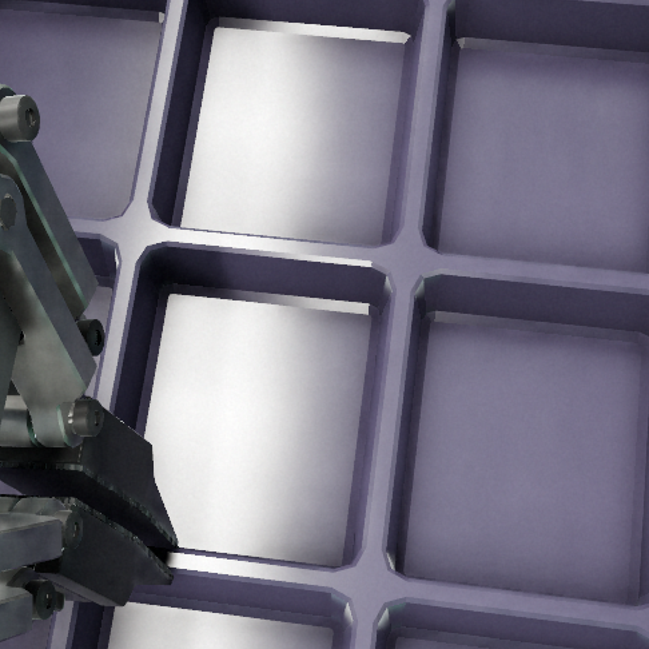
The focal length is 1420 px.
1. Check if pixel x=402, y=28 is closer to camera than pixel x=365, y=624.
no
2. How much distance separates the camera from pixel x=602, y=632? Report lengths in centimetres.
28.2 cm
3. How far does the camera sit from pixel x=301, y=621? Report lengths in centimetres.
29.7 cm
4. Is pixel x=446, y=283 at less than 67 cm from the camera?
yes
